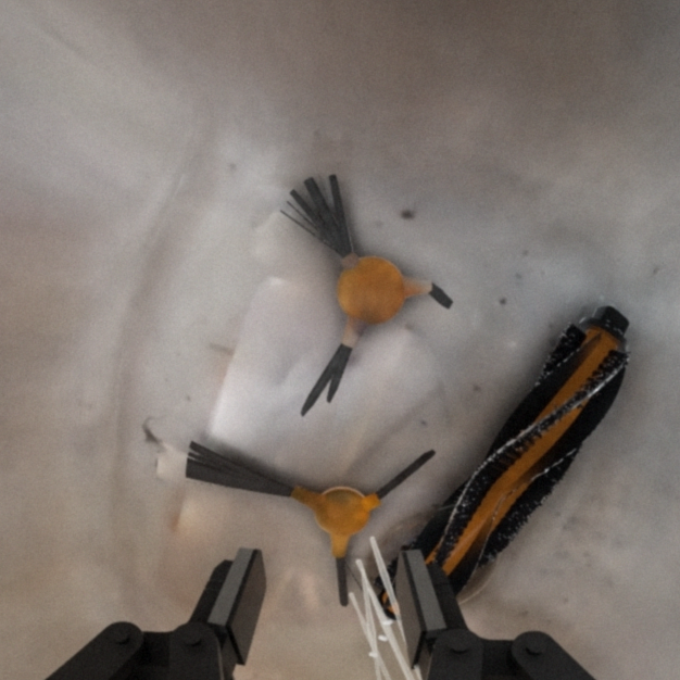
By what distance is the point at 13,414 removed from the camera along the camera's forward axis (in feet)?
0.312

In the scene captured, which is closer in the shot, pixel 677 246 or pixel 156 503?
pixel 677 246

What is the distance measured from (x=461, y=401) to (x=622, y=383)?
0.276 ft

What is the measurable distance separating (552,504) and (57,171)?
268 millimetres

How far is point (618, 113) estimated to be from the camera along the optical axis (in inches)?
2.40

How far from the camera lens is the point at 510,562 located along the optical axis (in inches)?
5.65

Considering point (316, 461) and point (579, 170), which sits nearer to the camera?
point (579, 170)

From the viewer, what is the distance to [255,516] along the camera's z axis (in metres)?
0.153

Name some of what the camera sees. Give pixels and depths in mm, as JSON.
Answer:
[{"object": "side brush", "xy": [329, 506], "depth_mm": 145}]

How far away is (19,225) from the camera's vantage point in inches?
3.22

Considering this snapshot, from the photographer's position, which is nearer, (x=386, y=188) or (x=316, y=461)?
(x=386, y=188)

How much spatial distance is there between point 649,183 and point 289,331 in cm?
15.9

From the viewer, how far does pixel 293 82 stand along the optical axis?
95 mm

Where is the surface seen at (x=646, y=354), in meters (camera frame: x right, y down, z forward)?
(0.144, 0.007, 0.115)

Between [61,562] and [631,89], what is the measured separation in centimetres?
30.9

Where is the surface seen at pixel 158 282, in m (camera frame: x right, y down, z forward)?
(-0.087, -0.027, 0.146)

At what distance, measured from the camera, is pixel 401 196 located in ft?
0.431

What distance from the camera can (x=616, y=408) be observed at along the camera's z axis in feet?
0.408
